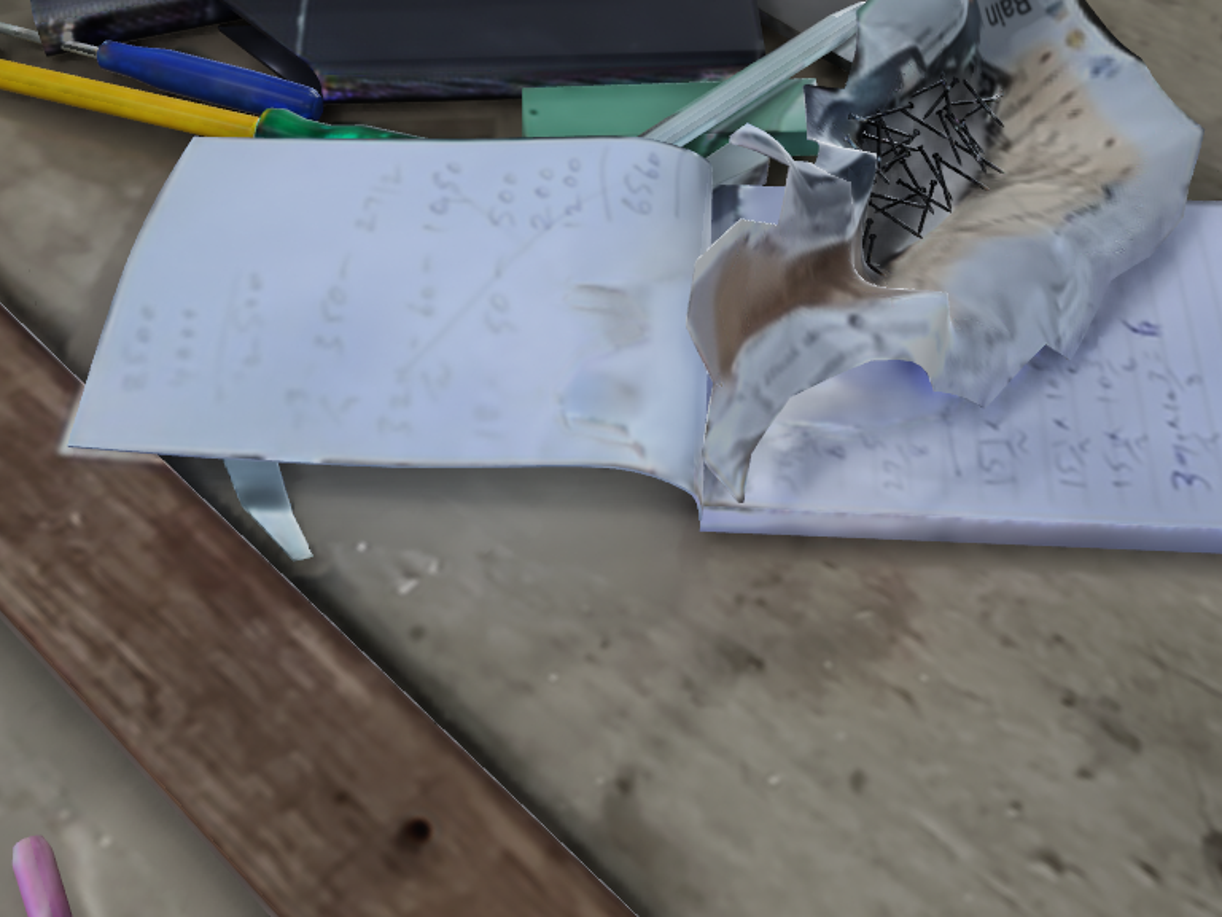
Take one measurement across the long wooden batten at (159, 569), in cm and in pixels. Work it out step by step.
Physical size ≈ 5.0 cm
Endpoints: (55, 678), (216, 511)
Size in the image = √((216 − 55)² + (678 − 511)²) = 232 px
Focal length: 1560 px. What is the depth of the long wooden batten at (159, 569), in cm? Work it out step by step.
Depth = focal length × physical size ÷ size in the image = 1560 × 5.0 ÷ 232 = 33.6 cm
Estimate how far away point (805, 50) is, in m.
0.445
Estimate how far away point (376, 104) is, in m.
0.457
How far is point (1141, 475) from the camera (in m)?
0.366
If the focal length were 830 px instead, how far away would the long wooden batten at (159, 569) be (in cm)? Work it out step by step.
Depth = focal length × physical size ÷ size in the image = 830 × 5.0 ÷ 232 = 17.9 cm
